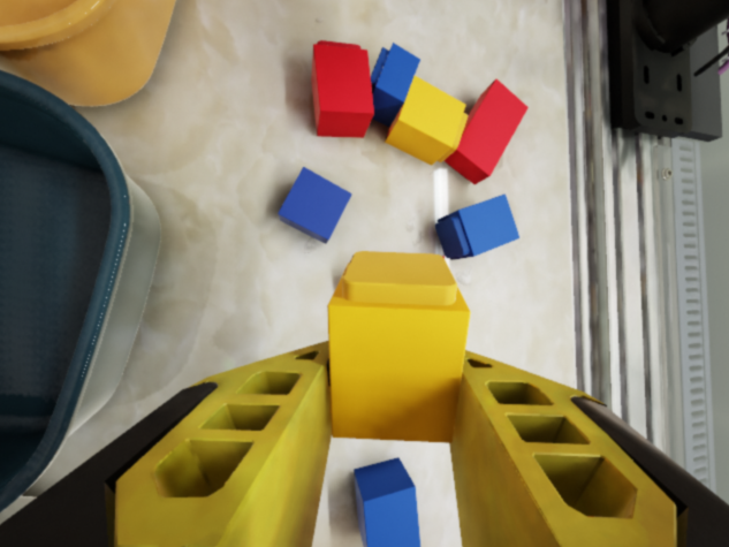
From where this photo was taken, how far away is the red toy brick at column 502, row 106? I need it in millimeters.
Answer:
Close to 208 mm.
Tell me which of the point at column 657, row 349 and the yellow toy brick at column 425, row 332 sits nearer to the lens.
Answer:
I'd say the yellow toy brick at column 425, row 332.
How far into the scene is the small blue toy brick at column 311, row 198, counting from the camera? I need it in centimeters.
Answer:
The depth is 18.0 cm.
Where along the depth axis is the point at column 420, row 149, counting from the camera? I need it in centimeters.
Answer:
Its depth is about 20.5 cm.
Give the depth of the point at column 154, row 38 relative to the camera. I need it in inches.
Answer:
6.8 in from the camera.
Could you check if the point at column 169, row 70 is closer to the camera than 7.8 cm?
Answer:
No
